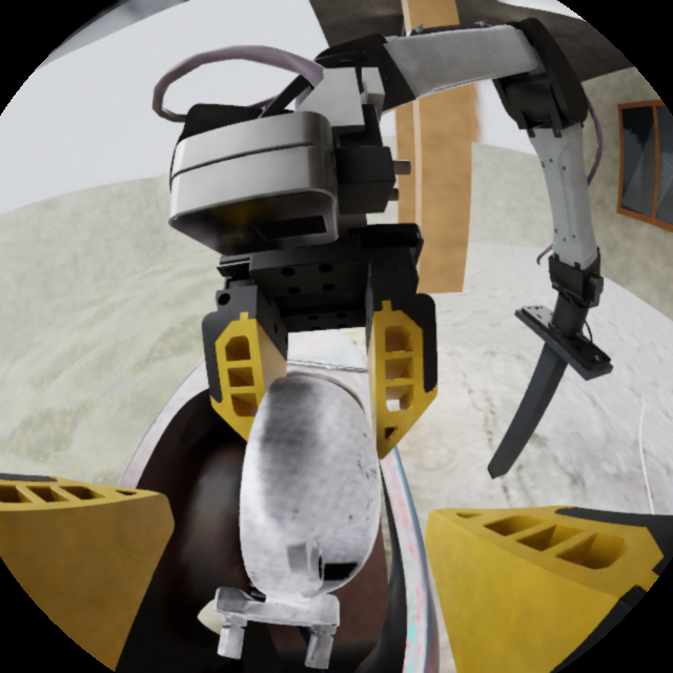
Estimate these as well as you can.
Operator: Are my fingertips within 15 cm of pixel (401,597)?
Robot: no
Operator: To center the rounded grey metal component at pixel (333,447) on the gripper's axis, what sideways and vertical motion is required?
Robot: right by 1.3 cm, up by 2.1 cm
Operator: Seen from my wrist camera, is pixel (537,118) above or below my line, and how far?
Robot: up by 30.0 cm
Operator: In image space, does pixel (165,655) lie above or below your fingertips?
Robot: below
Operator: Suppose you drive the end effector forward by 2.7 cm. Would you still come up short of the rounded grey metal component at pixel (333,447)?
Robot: no
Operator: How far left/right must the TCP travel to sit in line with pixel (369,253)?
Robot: right by 2.7 cm
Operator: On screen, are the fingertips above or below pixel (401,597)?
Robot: above
